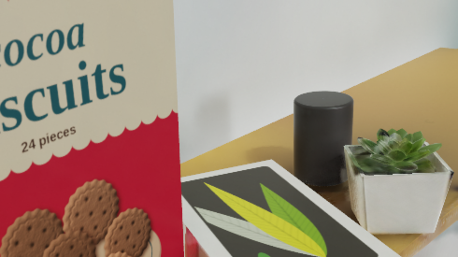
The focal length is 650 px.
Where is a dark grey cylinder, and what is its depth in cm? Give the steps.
Location: (326, 145)
Edges: (323, 90), (323, 185)
Size in the image = 185 - 90 = 95 px
Real size: about 7.0 cm
Depth = focal length * real size / size in the image = 650 * 7.0 / 95 = 47.9 cm
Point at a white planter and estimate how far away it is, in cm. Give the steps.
Location: (385, 196)
Edges: (347, 182), (452, 179)
Size in the image = sqrt((452 - 347)^2 + (182 - 179)^2) = 105 px
Real size: about 6.4 cm
Depth = focal length * real size / size in the image = 650 * 6.4 / 105 = 39.6 cm
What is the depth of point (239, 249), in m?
0.338
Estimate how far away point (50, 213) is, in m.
0.275
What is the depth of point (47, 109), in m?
0.260
